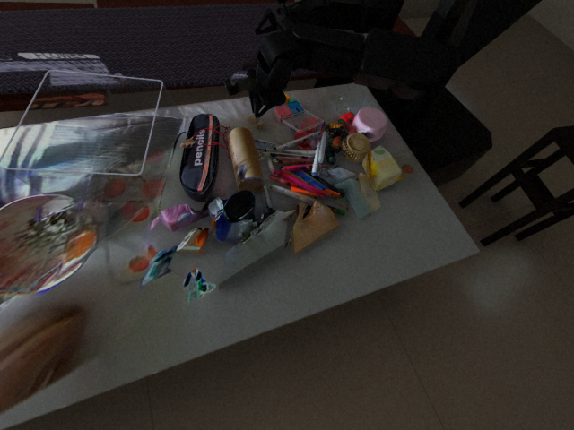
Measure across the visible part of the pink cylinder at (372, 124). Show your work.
True size ≈ 9.4 cm
Edges: (356, 114), (384, 132)
Apparent size = √((384 - 356)² + (132 - 114)²) = 33 px
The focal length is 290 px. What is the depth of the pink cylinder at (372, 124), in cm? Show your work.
Depth = focal length · true size / apparent size = 290 · 9.4 / 33 = 82.6 cm
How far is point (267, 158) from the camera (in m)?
0.764
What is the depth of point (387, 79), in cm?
59.6
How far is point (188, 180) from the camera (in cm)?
64.7
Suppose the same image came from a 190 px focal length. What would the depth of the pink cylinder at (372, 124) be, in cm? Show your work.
Depth = focal length · true size / apparent size = 190 · 9.4 / 33 = 54.1 cm
